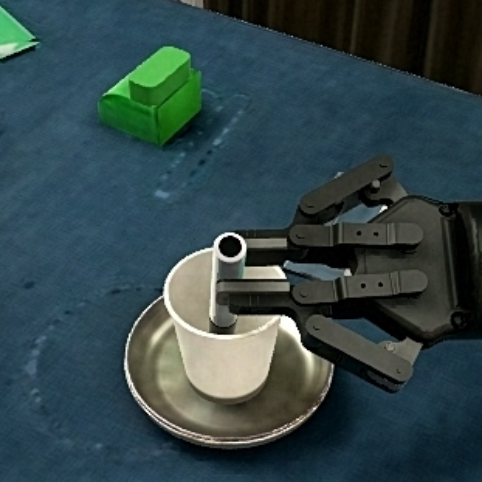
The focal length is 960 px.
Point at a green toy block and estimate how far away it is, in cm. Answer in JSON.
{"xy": [151, 87], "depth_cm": 75.7}
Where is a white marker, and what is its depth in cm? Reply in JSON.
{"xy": [231, 242], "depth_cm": 47.2}
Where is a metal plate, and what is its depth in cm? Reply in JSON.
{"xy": [214, 444], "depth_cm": 57.9}
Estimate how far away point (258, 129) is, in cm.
81.7
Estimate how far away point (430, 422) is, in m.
0.61
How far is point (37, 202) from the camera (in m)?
0.75
